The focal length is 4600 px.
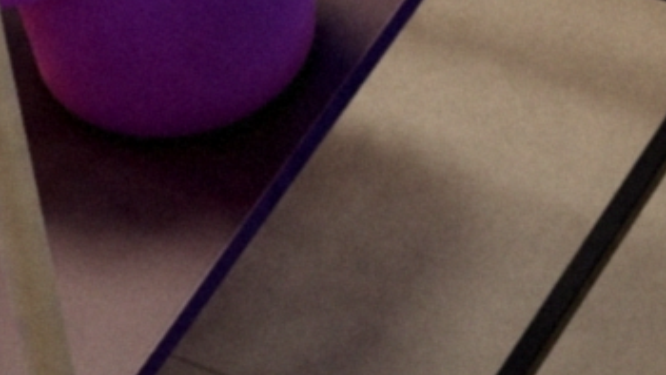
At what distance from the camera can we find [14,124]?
2.05 m

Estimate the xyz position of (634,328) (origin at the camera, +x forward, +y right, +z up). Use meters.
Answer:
(3.374, 0.221, -0.103)

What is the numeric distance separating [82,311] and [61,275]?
29 mm

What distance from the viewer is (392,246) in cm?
344.7

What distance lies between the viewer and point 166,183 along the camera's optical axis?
99.00 inches

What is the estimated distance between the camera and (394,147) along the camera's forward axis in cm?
351.2

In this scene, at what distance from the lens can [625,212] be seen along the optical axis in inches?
126.48

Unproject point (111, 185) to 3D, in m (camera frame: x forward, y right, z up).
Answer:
(2.517, -0.121, 0.001)

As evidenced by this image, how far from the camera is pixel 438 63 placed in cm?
356.6

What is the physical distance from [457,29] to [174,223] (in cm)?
111.7

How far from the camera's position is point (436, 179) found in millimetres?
3487

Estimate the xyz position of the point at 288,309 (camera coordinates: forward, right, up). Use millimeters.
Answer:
(3416, -33, -90)

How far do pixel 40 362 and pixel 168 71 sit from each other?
0.35 m

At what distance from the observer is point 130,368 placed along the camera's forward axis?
243.1cm

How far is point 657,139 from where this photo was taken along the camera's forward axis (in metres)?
3.25
